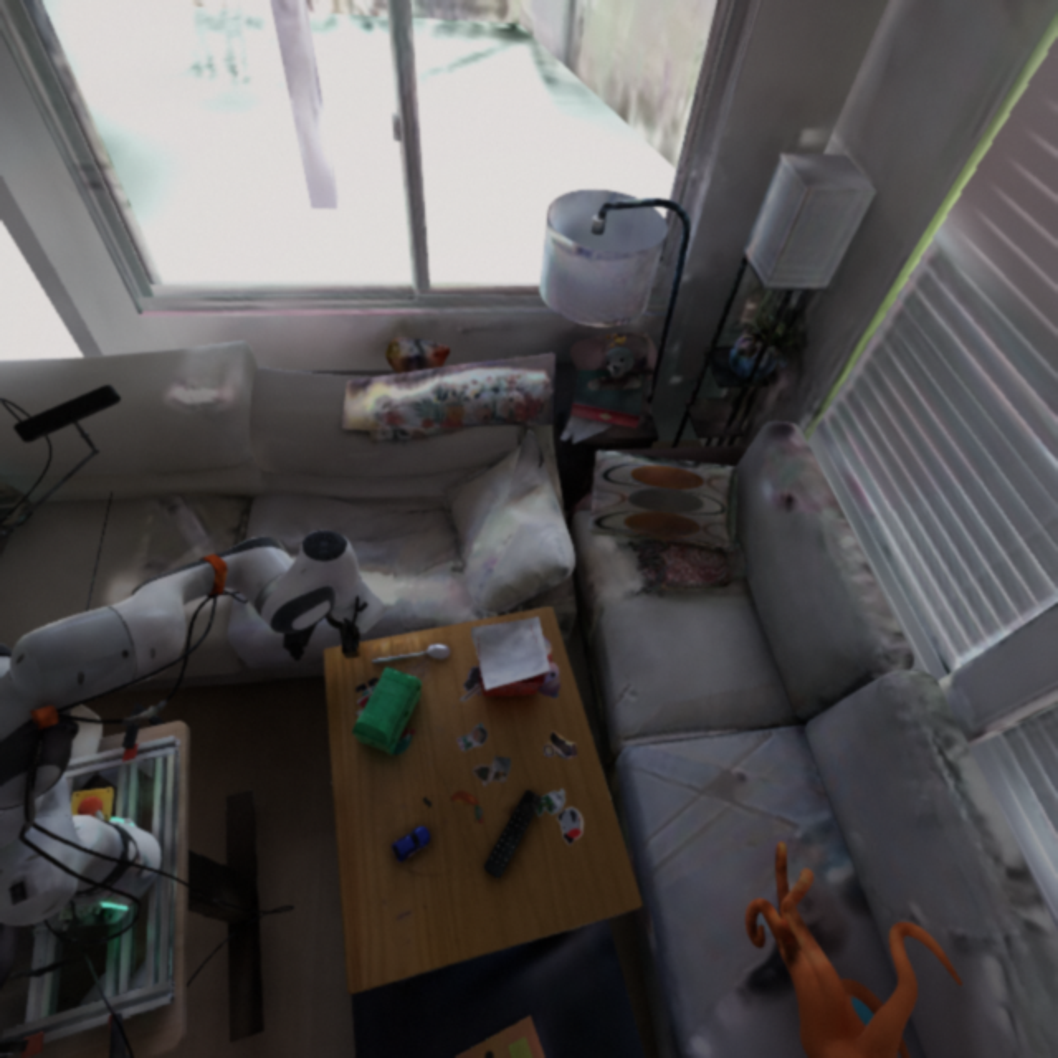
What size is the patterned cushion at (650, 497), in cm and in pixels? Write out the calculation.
Physical size ≈ 49.1 cm
Edges: (591, 492), (737, 506)
Size in pixels = √((737 - 591)² + (506 - 492)²) = 147 px
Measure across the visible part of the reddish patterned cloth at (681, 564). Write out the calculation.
Physical size ≈ 38.0 cm
Edges: (634, 569), (746, 558)
Size in pixels = √((746 - 634)² + (569 - 558)²) = 113 px
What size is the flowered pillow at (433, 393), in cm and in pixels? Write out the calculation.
Physical size ≈ 70.3 cm
Edges: (345, 396), (553, 389)
Size in pixels = √((553 - 345)² + (396 - 389)²) = 208 px
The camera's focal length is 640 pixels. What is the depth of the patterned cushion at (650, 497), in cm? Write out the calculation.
Depth = focal length · physical size / size in pixels = 640 · 49.1 / 147 = 213.8 cm
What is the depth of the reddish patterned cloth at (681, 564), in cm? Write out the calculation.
Depth = focal length · physical size / size in pixels = 640 · 38.0 / 113 = 215.2 cm
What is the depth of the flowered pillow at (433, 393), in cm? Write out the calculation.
Depth = focal length · physical size / size in pixels = 640 · 70.3 / 208 = 216.3 cm
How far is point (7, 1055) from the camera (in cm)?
112.8
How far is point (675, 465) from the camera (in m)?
2.144
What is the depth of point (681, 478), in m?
2.119
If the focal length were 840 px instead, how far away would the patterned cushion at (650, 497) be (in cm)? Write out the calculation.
Depth = focal length · physical size / size in pixels = 840 · 49.1 / 147 = 280.6 cm
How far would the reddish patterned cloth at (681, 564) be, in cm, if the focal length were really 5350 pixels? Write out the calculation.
Depth = focal length · physical size / size in pixels = 5350 · 38.0 / 113 = 1799.1 cm
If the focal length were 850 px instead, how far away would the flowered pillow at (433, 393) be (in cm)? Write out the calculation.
Depth = focal length · physical size / size in pixels = 850 · 70.3 / 208 = 287.3 cm
